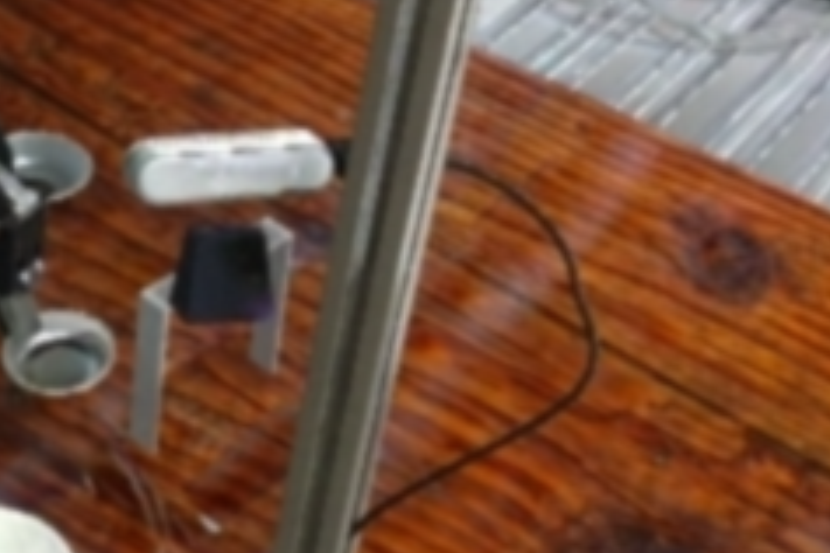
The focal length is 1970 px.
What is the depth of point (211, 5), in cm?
157.8
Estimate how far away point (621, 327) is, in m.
1.356
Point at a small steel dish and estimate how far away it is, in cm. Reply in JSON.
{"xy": [40, 365], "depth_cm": 116.1}
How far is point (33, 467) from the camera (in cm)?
115.3
